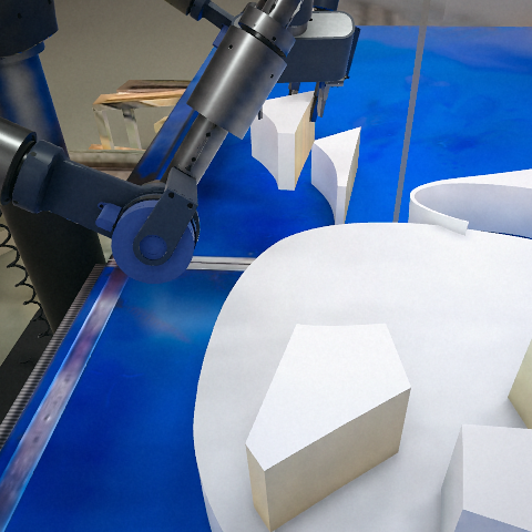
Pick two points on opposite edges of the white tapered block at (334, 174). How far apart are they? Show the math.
Real size ≈ 10.7 cm
Edges: (311, 172), (355, 176)
Apparent size = √((355 − 311)² + (176 − 172)²) = 44 px
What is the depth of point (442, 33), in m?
2.363
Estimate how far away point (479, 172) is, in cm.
128.0
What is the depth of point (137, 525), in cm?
59.1
